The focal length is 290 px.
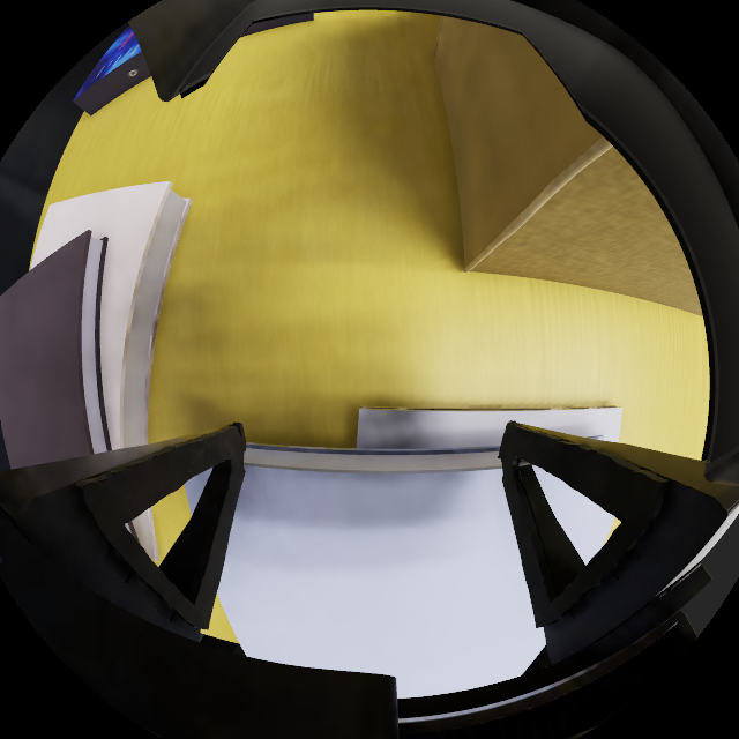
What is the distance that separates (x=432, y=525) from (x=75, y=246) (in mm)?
235

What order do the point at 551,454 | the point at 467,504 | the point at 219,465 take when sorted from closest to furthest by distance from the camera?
the point at 551,454 → the point at 219,465 → the point at 467,504

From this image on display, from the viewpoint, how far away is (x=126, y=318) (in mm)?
114

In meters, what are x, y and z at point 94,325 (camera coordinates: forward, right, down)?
(0.111, -0.154, -0.025)

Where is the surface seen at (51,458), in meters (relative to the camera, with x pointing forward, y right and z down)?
(0.101, -0.207, 0.058)

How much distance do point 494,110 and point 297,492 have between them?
16.9 centimetres

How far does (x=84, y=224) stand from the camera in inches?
4.39

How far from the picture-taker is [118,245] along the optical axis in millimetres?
112

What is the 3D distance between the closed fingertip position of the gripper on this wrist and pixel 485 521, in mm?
62

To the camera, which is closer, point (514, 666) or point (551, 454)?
point (551, 454)

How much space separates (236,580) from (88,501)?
0.379ft

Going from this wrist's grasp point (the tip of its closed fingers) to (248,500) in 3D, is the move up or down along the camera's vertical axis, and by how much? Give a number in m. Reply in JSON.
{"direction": "down", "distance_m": 0.030}

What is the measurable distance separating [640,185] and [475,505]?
12.2 cm

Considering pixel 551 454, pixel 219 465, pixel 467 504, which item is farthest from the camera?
pixel 467 504

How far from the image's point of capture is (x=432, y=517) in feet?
0.342

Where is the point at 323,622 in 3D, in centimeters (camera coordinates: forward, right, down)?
(10.8, -2.3, 12.9)

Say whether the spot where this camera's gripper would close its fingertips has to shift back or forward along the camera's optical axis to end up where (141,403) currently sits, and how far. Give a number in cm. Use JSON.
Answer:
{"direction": "forward", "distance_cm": 4.3}

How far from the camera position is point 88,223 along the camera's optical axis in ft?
0.365

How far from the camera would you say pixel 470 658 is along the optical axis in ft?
0.360

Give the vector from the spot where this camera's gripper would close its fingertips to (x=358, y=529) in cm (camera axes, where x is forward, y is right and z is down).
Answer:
(1.1, -0.5, 4.0)

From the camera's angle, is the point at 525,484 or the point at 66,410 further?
the point at 66,410

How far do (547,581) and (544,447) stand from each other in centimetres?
3.9

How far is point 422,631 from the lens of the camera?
10.8cm

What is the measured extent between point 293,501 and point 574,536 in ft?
0.449

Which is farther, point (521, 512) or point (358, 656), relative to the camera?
point (358, 656)

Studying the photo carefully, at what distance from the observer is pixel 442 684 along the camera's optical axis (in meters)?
0.112

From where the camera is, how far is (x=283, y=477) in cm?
10.4
